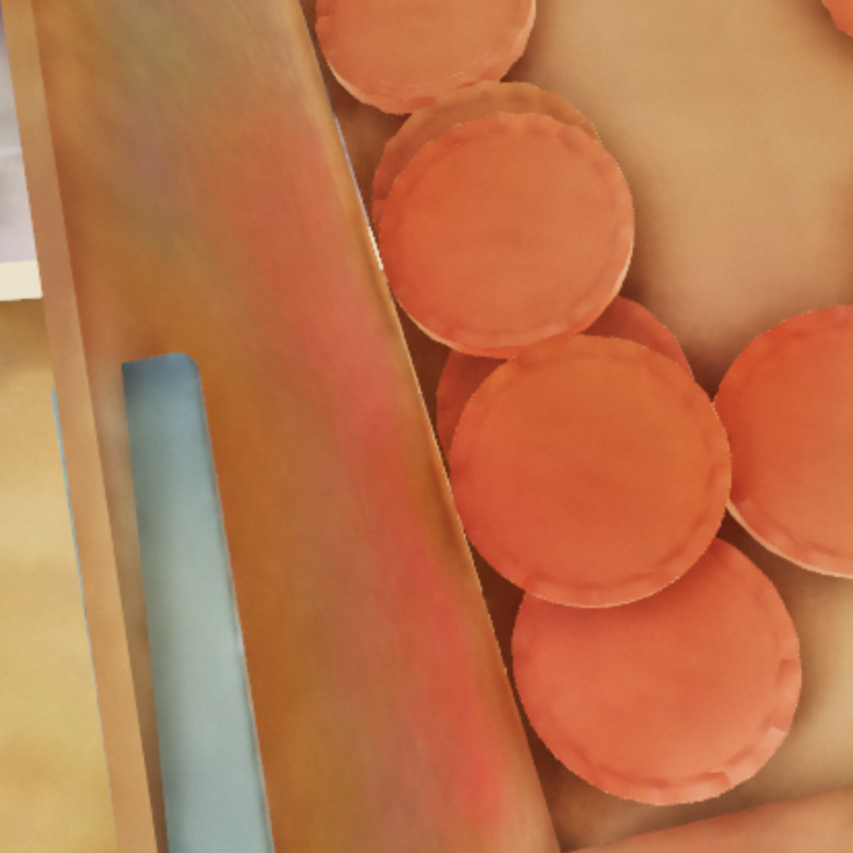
### How much is the width of the red disc at <608, 460> in metres?
around 0.032 meters

### Please report the distance between the lens and the red disc at <608, 460>. Measure in metres.
around 0.113 meters

